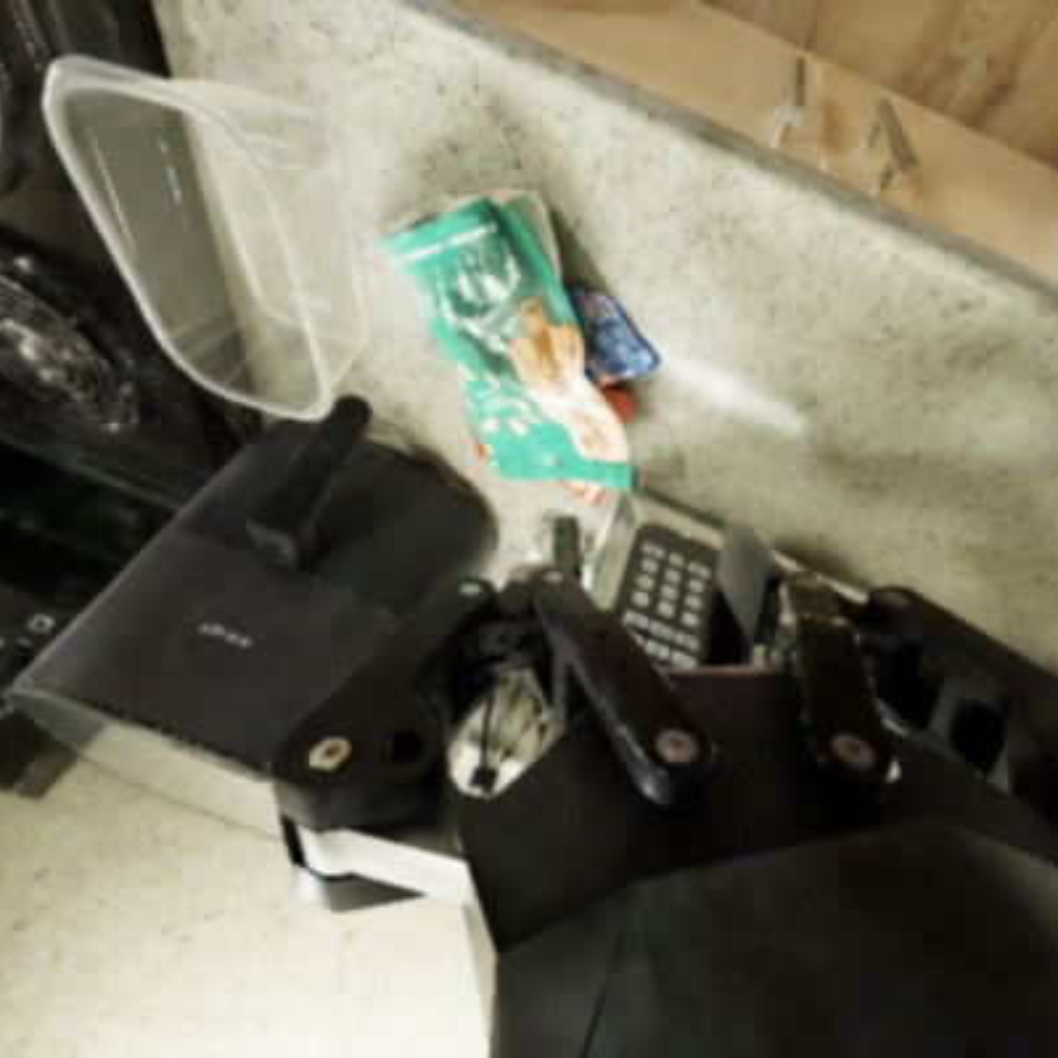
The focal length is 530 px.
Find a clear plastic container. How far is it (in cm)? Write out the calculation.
Position in the image: (173, 183)
Endpoints: (122, 274), (338, 160)
Size in the image = sqrt((338 - 122)^2 + (274 - 160)^2) = 244 px
Physical size: about 15.4 cm
Depth = focal length * physical size / size in the image = 530 * 15.4 / 244 = 33.5 cm
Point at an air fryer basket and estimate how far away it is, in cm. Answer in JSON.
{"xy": [350, 490], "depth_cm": 46.1}
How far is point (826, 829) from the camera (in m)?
0.070
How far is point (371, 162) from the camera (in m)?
0.322
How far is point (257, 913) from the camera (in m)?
0.504
